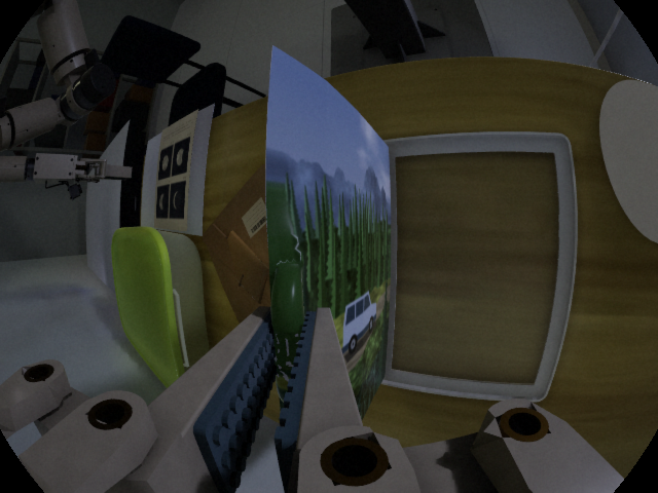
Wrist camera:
| measured distance the picture sheet at pixel (x=179, y=156) to the chair at pixel (x=128, y=49) | 830 mm |
| nearest pick (the chair at pixel (x=128, y=49), the picture sheet at pixel (x=179, y=156)) | the picture sheet |
| Euclidean the point at (x=419, y=29)–the green lid storage box at pixel (x=184, y=296) | 814 mm |
| the point at (x=336, y=324) depth estimate | 117 mm |
| the green lid storage box at pixel (x=184, y=296) z distance from camera | 328 mm |
| estimated depth of the point at (x=548, y=373) | 143 mm |
